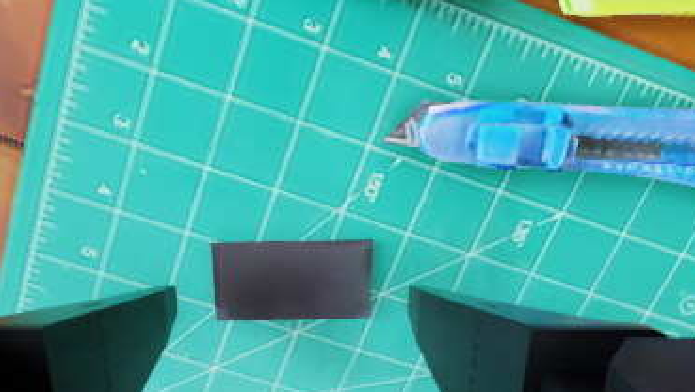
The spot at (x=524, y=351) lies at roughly 10.2 cm from the camera.
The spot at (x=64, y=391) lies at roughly 9.8 cm from the camera.
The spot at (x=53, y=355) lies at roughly 9.4 cm from the camera.
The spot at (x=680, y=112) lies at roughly 17.4 cm from the camera.
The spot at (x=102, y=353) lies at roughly 11.3 cm from the camera.
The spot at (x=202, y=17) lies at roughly 15.7 cm from the camera.
